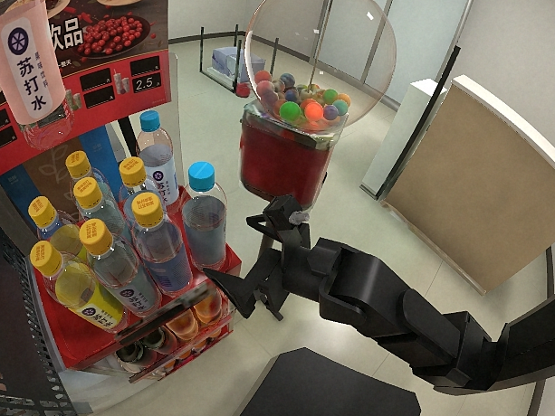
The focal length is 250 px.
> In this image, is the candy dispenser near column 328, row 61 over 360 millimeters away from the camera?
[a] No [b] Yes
a
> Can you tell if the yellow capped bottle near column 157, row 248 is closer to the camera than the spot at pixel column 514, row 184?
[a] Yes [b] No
a
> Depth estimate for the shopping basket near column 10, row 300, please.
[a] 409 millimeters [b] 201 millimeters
b
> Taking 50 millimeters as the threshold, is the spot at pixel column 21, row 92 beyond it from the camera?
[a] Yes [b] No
a
